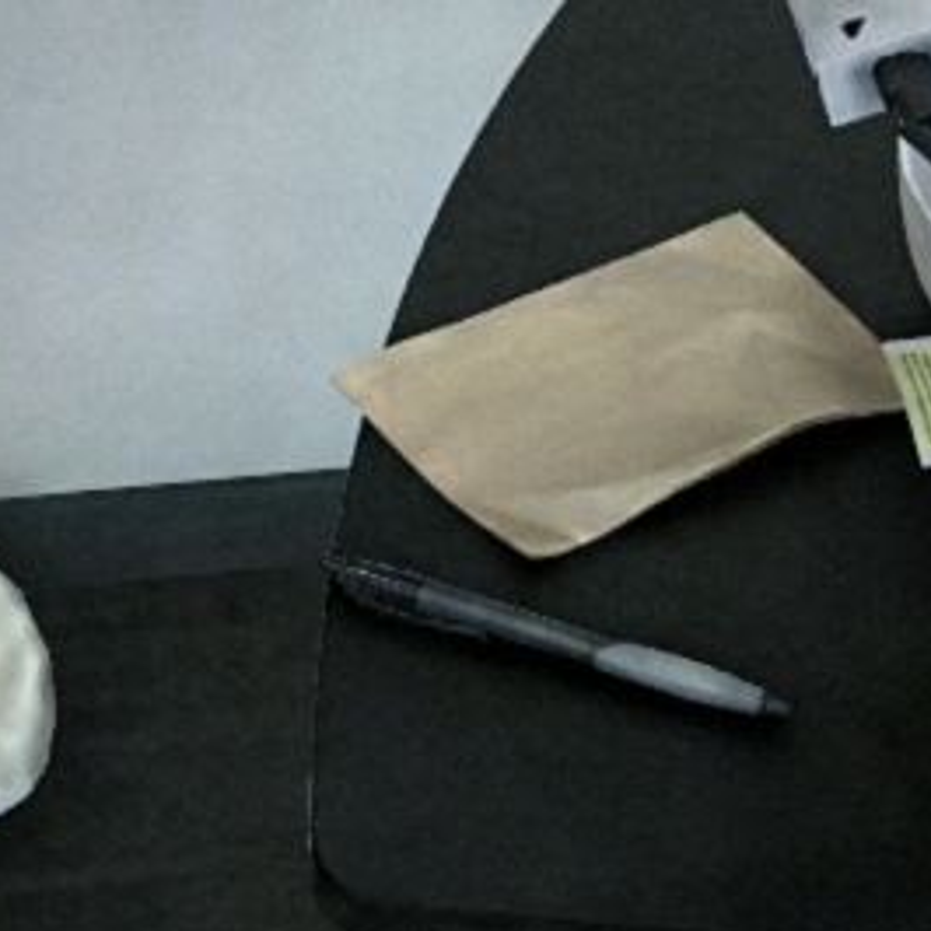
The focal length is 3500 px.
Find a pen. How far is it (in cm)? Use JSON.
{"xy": [596, 649], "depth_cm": 101.1}
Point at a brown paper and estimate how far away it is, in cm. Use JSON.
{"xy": [733, 316], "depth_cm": 113.1}
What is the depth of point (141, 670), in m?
2.342
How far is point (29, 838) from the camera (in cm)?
223.3
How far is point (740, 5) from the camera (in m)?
1.262
